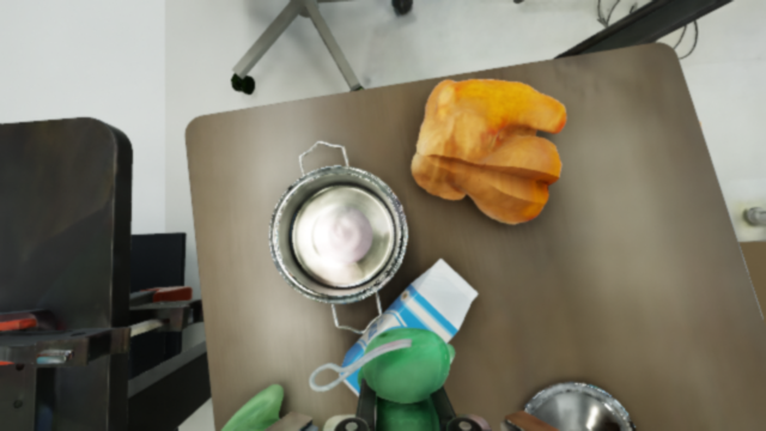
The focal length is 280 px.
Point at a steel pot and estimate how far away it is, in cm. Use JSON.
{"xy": [360, 244], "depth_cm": 23.4}
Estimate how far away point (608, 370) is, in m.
0.226
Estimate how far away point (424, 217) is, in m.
0.239
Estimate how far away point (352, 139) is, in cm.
24.6
